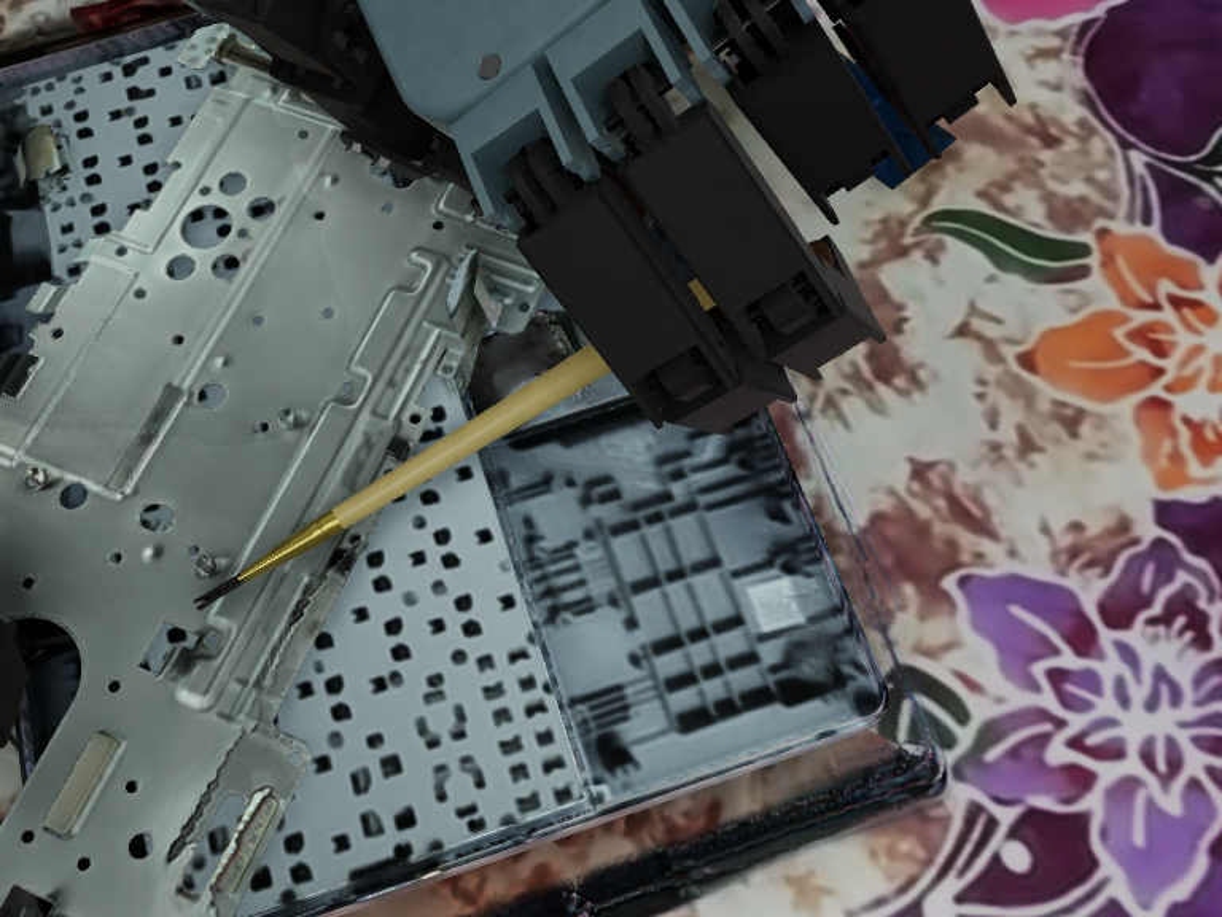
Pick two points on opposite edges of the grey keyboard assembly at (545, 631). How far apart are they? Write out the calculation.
Real span ≈ 15.5 cm
Edge pixels: (275, 726), (822, 535)
Apparent span = √((822 - 275)² + (726 - 535)²) = 579 px
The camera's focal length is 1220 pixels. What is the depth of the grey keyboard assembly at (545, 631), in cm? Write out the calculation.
Depth = focal length × real span / apparent span = 1220 × 15.5 / 579 = 32.7 cm
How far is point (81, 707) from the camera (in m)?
0.323
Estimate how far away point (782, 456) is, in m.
0.343
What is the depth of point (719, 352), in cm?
25.8
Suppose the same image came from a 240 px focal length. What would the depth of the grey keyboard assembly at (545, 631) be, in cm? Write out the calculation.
Depth = focal length × real span / apparent span = 240 × 15.5 / 579 = 6.4 cm
